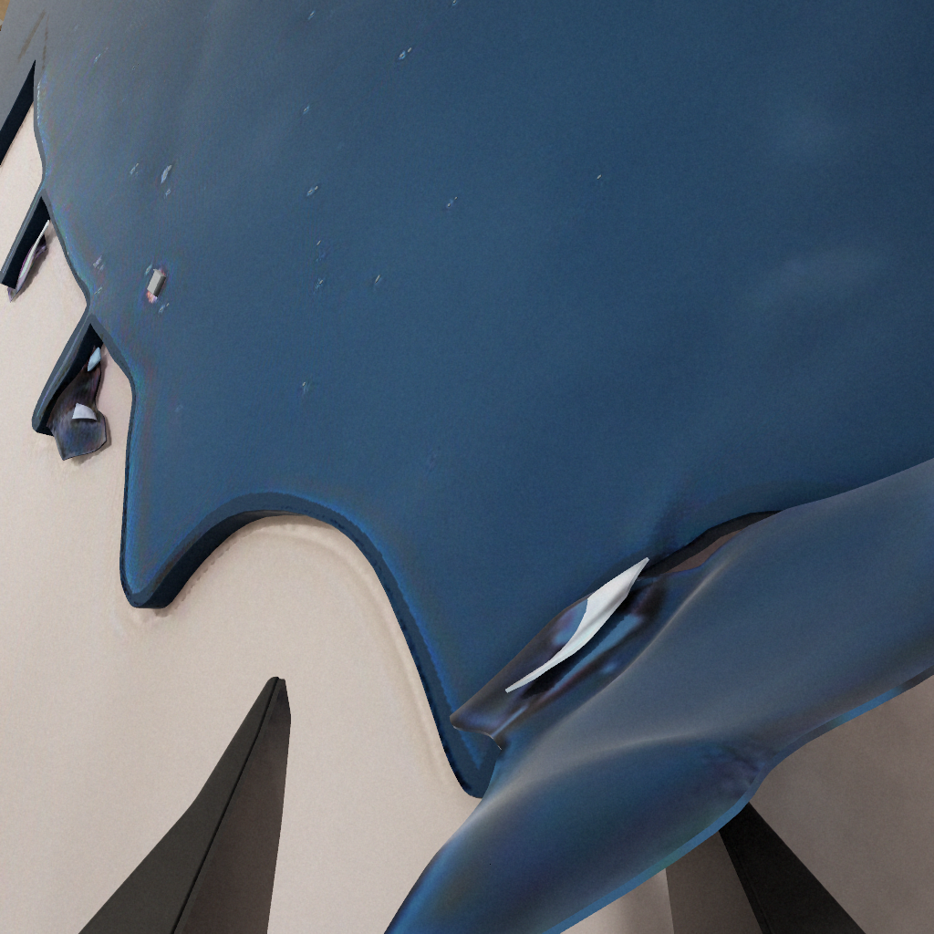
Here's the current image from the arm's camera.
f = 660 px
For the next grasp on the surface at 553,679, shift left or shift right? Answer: Right
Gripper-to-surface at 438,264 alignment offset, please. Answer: Left by 0.012m; up by 0.055m
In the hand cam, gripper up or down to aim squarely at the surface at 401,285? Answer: Up
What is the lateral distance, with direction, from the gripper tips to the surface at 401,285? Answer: Left by 0.028m
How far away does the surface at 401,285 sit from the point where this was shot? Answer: Approx. 0.277m
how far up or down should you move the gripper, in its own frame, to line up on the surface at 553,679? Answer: Down by 0.019m
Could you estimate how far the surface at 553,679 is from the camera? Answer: Approx. 0.161m
